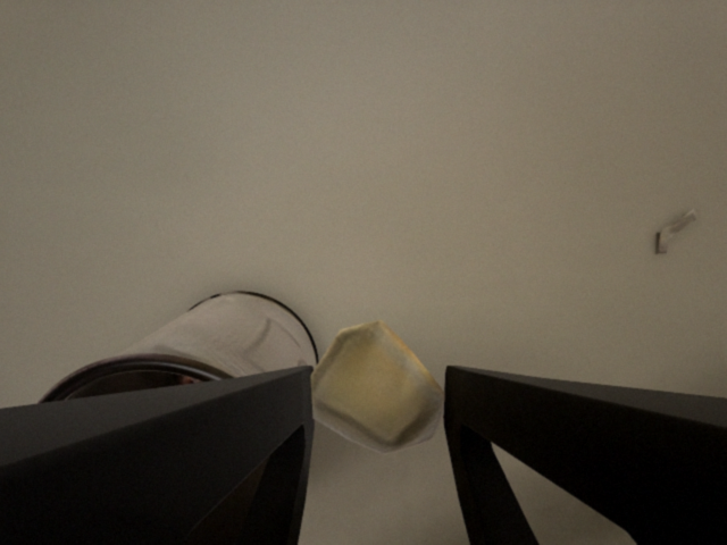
Prompt: what's the in-plane offset to the paper scrap at (682,225) from the tool tip's line
Response: Right 16.2 cm, up 2.9 cm

Prompt: Along the gripper's axis, how far is the paper scrap at (682,225) ahead of the jaws?
Response: Roughly 12.3 cm

